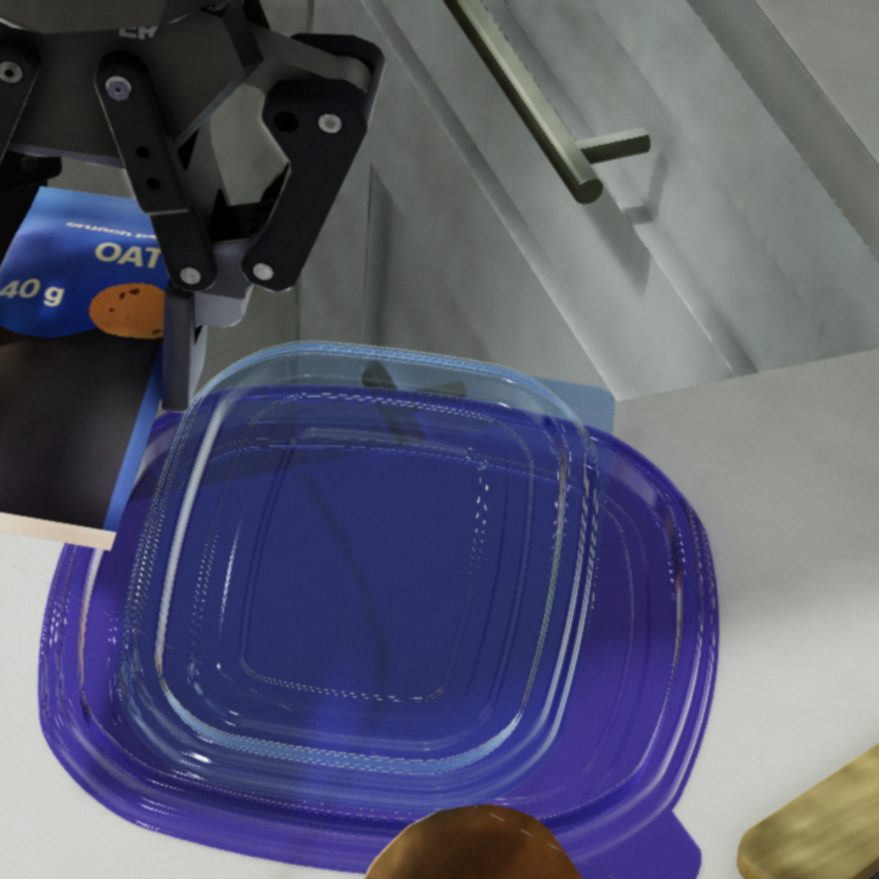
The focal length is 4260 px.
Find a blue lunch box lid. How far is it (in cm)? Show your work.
Position in the image: (384, 625)
Edge pixels: (138, 541), (591, 612)
Apparent size = sqrt((591 - 138)^2 + (612 - 541)^2) = 459 px
Actual size ≈ 11.8 cm
Depth = focal length * actual size / apparent size = 4260 * 11.8 / 459 = 109.5 cm
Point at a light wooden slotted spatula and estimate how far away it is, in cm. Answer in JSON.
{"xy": [817, 857], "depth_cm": 104.3}
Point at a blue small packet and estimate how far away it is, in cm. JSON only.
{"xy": [54, 471], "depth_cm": 99.1}
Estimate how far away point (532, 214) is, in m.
1.592
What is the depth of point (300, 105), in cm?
95.3
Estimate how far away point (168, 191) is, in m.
0.973
